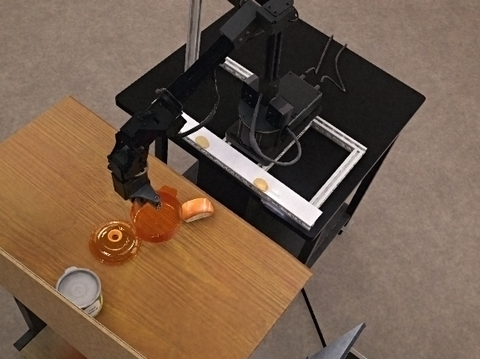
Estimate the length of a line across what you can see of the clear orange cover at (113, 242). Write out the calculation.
Actual size: about 8.3 cm
Edges: (102, 222), (125, 262)
Apparent size = sqrt((125 - 102)^2 + (262 - 222)^2) = 46 px
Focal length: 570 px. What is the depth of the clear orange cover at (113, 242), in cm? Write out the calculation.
Distance from the camera = focal length * actual size / apparent size = 570 * 8.3 / 46 = 102.8 cm
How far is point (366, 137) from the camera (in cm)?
126.4
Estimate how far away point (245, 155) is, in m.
1.183
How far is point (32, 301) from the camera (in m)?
0.852
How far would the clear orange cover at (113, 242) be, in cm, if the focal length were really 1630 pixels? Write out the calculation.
Distance from the camera = focal length * actual size / apparent size = 1630 * 8.3 / 46 = 294.1 cm
